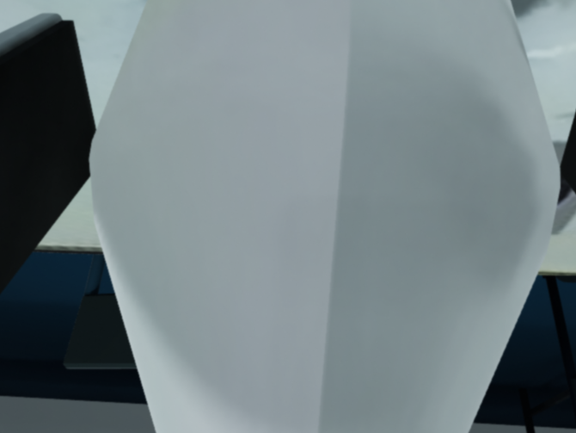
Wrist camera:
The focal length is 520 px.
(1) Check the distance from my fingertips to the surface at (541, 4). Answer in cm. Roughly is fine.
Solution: Approx. 9 centimetres
